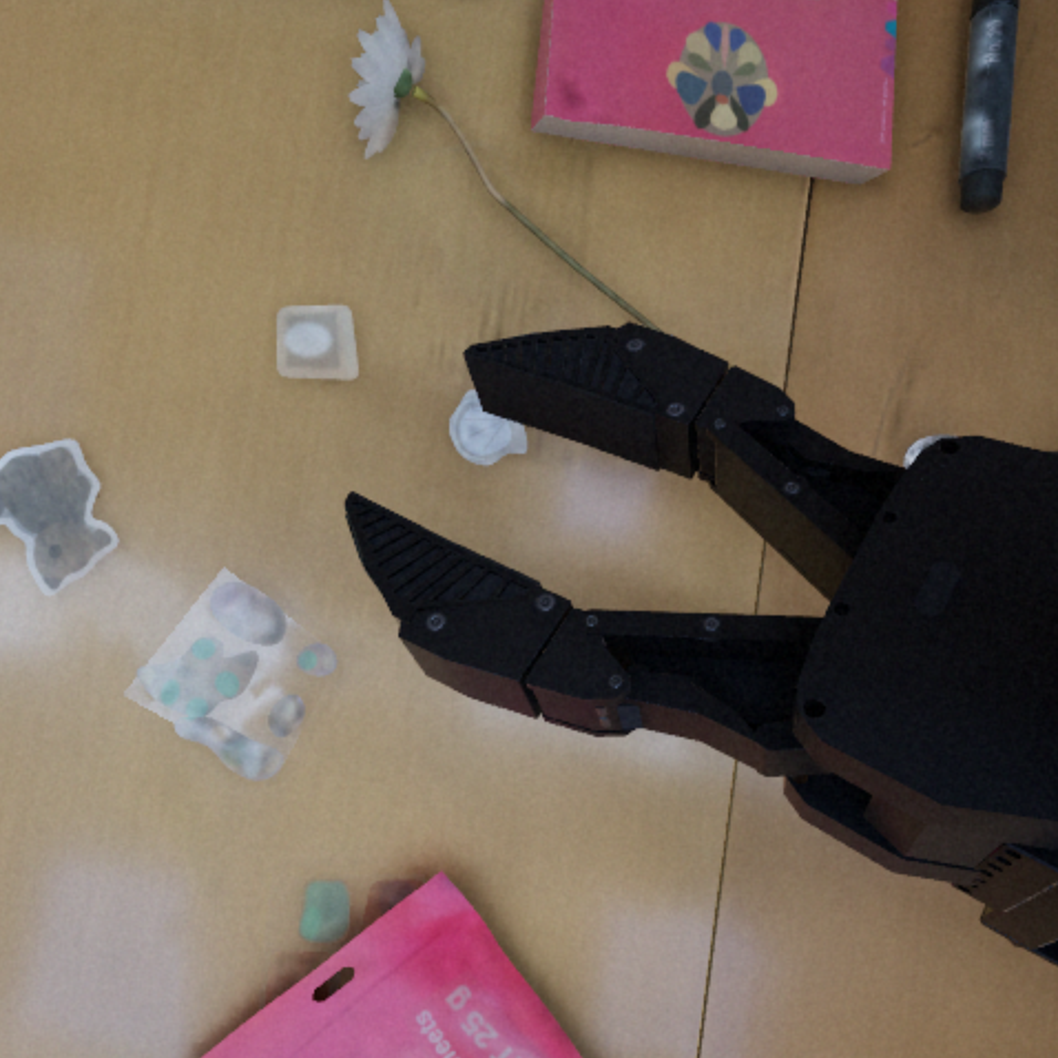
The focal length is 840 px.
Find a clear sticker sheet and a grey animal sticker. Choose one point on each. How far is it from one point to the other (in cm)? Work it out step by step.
Clear sticker sheet: at (271, 669), depth ≈ 34.8 cm
Grey animal sticker: at (34, 512), depth ≈ 33.8 cm
Offset in the image plane ≈ 11.4 cm
Depth offset = 34.8 − 33.8 = 1.0 cm
Straight-line distance = √(offset in the image plane² + depth offset²) = √(11.4² + 1.0²) = 11.4 cm
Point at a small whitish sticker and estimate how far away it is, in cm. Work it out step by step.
Pixel: (319, 350)
Opposite edges: (277, 343), (356, 343)
Size in pixels = 356 − 277 = 79 px
Real size ≈ 3.4 cm
Distance from the camera = focal length × real size ÷ size in pixels = 840 × 3.4 ÷ 79 = 36.2 cm
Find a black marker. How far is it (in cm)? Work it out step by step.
Pixel: (979, 189)
Opposite edges: (979, 214), (995, 4)
Size in pixels = √((995 − 979)² + (214 − 4)²) = 211 px
Real size ≈ 10.0 cm
Distance from the camera = focal length × real size ÷ size in pixels = 840 × 10.0 ÷ 211 = 39.8 cm
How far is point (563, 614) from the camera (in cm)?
20.1
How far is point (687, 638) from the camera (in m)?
0.189
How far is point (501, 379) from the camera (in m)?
0.256
